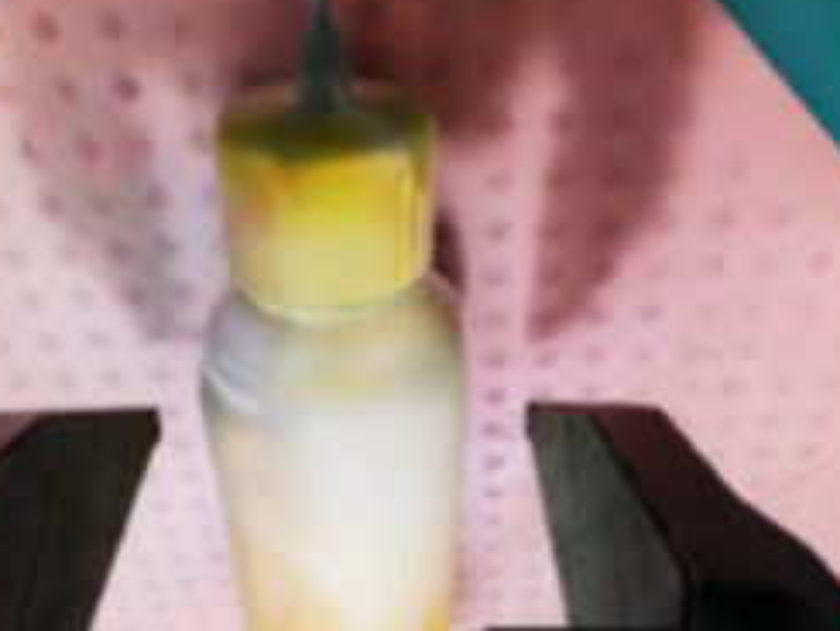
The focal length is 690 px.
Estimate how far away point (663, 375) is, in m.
0.11
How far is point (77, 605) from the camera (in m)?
0.07
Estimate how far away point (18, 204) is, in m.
0.09
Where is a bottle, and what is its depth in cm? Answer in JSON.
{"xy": [368, 474], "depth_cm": 7.8}
